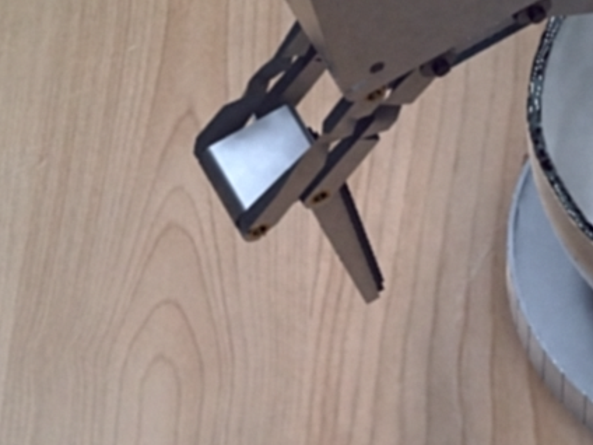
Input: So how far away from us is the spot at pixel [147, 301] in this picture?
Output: about 1175 millimeters
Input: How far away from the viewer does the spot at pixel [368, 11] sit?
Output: about 949 millimeters
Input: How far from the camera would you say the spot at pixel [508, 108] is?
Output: about 1219 millimeters
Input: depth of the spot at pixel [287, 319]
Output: about 1169 millimeters
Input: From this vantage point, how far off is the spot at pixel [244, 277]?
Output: about 1180 millimeters
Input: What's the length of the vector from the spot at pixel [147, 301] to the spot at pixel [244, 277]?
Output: about 30 millimeters
